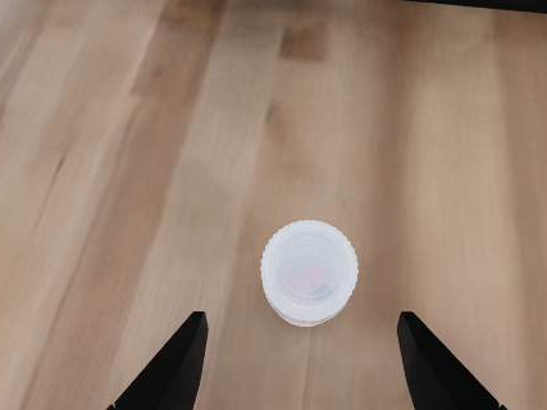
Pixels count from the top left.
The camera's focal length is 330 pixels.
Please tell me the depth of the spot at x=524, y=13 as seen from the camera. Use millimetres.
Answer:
The spot at x=524, y=13 sits about 216 millimetres away.
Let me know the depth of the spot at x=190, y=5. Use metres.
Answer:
0.236 metres.
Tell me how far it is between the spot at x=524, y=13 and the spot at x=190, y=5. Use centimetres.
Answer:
The distance is about 23.0 centimetres.
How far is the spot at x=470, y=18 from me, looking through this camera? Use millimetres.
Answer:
I'd say 217 millimetres.
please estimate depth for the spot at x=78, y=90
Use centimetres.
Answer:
Roughly 21.5 centimetres from the viewpoint.
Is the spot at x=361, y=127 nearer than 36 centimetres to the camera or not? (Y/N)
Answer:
Y
